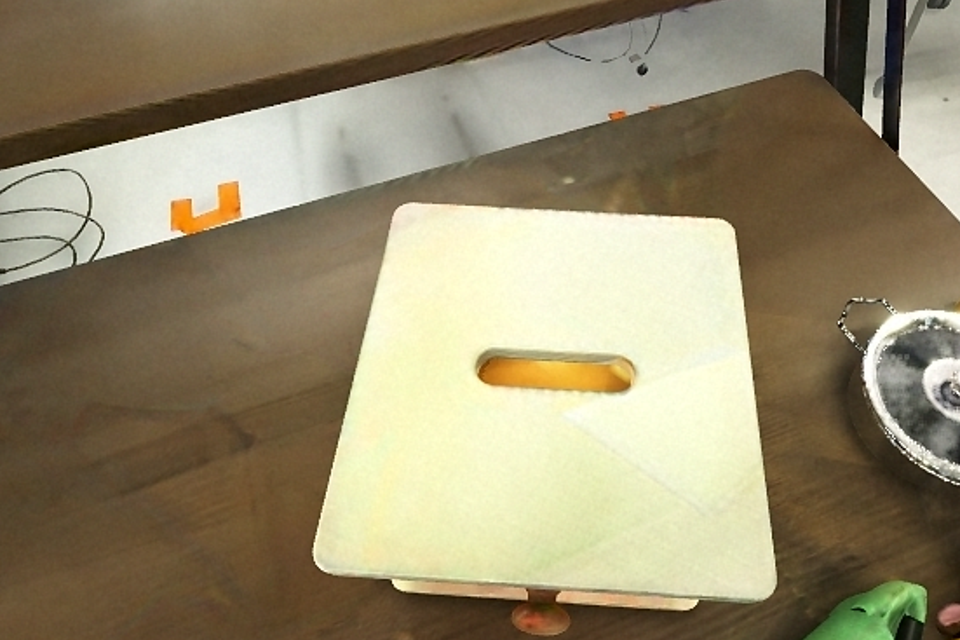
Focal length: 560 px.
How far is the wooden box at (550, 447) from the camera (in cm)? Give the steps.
True span ≈ 16.8 cm
Edges: (541, 634), (563, 211)
Span in the image = sqrt((563 - 541)^2 + (634 - 211)^2) = 424 px
Depth = focal length * true span / span in the image = 560 * 16.8 / 424 = 22.2 cm
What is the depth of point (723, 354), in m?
0.211
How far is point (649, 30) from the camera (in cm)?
162.4
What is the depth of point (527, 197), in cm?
39.2
